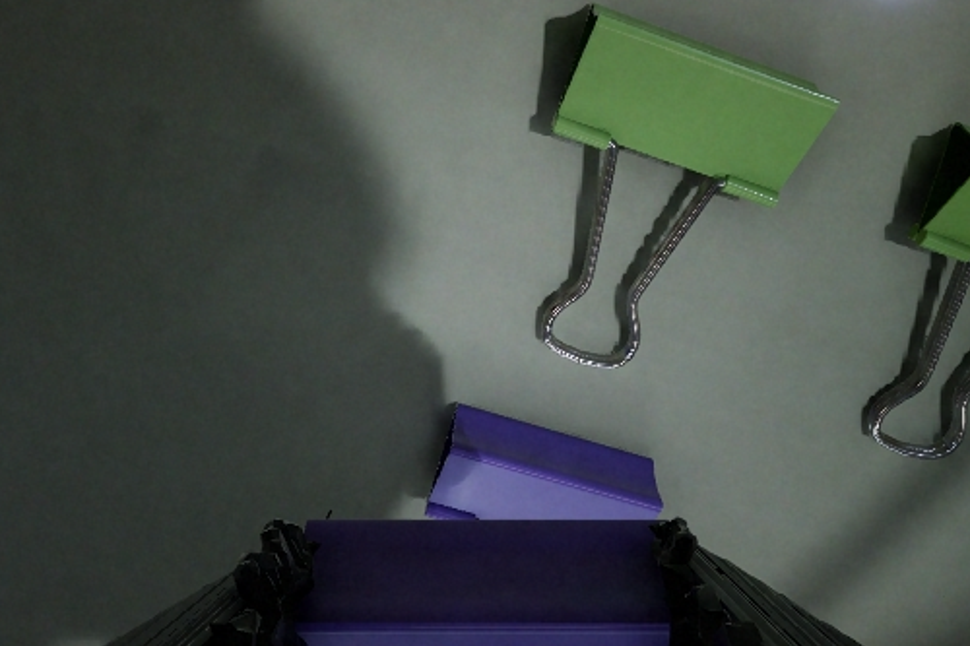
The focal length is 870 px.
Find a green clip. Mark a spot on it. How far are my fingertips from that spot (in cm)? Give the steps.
Where the fingertips would meet: pixel (488, 596), depth ≈ 8.0 cm
Green clip: pixel (778, 115), depth ≈ 11.0 cm
Forward = object depth - fingertip depth = 11.0 - 8.0 = 3.0 cm
Right of the fingertips ≈ 3.6 cm
Down from the fingertips ≈ -5.0 cm
Distance = √(forward² + right² + down²) = √(3.0² + 3.6² + (-5.0)²) = 6.9 cm
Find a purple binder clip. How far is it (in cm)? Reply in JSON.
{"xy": [371, 604], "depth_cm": 6.8}
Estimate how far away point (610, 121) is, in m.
0.114
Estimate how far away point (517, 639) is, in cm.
6.8
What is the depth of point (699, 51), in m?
0.106
